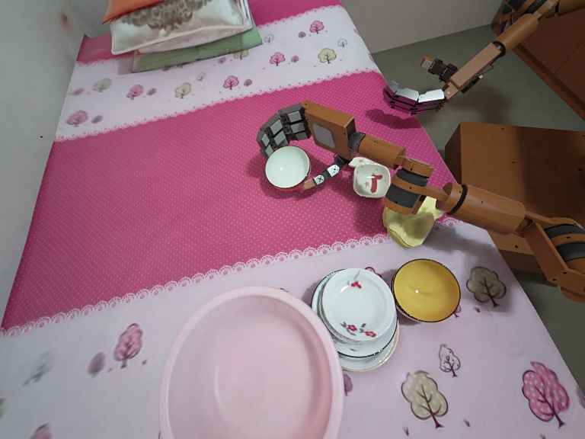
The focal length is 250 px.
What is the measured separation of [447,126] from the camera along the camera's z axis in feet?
4.805

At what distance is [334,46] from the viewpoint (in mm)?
1045

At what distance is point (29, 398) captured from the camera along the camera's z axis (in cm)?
59.5

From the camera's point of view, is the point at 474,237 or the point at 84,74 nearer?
the point at 474,237

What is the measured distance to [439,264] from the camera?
0.533 meters

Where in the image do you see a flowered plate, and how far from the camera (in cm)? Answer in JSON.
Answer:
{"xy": [347, 300], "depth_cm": 50.5}

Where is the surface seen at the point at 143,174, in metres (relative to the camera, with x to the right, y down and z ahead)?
(-0.515, -0.154, 0.856)

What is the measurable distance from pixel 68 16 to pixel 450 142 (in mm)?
1924

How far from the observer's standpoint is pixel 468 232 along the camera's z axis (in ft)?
2.171

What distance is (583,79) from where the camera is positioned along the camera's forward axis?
1324 mm

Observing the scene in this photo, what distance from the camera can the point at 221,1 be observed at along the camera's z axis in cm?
92.3

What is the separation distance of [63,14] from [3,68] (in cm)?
58.0

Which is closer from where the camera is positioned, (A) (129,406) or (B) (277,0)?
(A) (129,406)

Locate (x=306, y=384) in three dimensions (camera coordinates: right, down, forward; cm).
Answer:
(3.1, 35.7, 53.6)

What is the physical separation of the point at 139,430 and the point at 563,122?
7.454ft

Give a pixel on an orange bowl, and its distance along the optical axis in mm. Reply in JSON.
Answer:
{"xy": [423, 299], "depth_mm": 570}

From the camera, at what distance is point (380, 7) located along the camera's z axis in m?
1.562

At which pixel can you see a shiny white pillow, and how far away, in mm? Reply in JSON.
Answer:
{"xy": [127, 39], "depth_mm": 955}

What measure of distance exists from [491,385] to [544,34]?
200.9 cm

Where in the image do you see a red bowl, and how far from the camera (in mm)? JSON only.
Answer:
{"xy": [278, 170], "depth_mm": 747}

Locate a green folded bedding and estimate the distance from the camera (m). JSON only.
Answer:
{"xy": [150, 64], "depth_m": 1.096}

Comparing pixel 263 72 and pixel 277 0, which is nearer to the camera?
pixel 263 72
